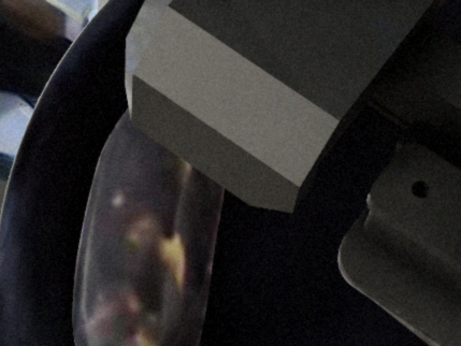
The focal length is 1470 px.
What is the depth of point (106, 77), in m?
0.38
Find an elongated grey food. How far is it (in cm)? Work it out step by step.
Location: (168, 265)
Edge pixels: (78, 250), (211, 271)
Span in the image = √((211 − 78)² + (271 − 250)²) = 135 px
Physical span ≈ 3.3 cm
Depth = focal length × physical span ÷ span in the image = 1470 × 3.3 ÷ 135 = 35.9 cm
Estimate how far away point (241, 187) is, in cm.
24.9
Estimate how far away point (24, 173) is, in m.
0.36
